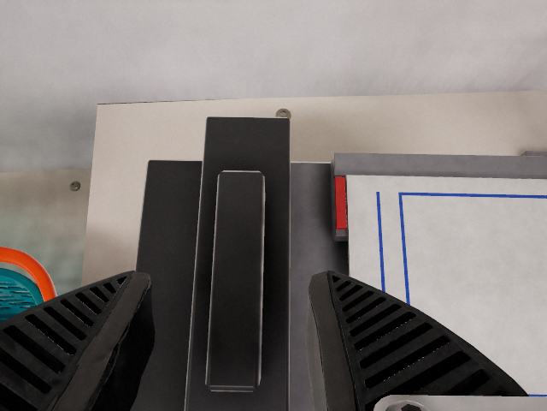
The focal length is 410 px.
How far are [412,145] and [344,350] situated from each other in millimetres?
309

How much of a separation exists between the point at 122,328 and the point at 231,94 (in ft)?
0.998

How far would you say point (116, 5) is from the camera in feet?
0.874

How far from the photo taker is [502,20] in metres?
0.293

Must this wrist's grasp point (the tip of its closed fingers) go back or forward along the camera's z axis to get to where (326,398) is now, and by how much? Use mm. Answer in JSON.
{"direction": "back", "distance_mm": 48}

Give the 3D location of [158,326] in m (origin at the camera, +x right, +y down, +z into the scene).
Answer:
(-0.054, 0.057, 0.193)

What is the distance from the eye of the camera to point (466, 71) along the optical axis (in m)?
0.349

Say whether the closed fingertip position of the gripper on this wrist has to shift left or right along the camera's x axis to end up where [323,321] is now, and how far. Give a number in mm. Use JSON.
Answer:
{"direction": "right", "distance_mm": 24}

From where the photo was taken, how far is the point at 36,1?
260 mm

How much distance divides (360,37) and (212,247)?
221mm

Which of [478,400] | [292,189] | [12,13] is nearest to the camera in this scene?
[478,400]

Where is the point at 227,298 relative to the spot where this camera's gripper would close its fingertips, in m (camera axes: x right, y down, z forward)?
(-0.002, -0.001, 0.003)

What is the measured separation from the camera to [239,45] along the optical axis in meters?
0.309

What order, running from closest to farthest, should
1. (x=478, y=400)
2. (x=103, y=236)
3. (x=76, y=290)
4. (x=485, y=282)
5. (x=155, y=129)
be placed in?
1. (x=478, y=400)
2. (x=76, y=290)
3. (x=485, y=282)
4. (x=103, y=236)
5. (x=155, y=129)

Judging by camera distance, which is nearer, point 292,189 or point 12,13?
point 292,189

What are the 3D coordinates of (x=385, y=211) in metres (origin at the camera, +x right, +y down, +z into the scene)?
(0.050, 0.003, 0.183)

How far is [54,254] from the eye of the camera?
482 mm

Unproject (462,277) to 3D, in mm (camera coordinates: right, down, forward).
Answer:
(80, 31, 174)

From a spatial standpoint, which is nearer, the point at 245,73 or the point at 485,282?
the point at 485,282

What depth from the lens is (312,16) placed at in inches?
11.12

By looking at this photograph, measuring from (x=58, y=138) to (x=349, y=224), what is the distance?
0.373m

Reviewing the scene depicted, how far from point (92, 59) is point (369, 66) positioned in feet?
0.718

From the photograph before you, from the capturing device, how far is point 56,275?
475mm

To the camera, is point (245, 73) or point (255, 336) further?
point (245, 73)

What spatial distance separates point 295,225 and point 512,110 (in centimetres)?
29.3

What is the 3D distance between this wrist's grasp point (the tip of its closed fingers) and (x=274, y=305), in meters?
0.029

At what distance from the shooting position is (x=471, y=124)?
0.371 m
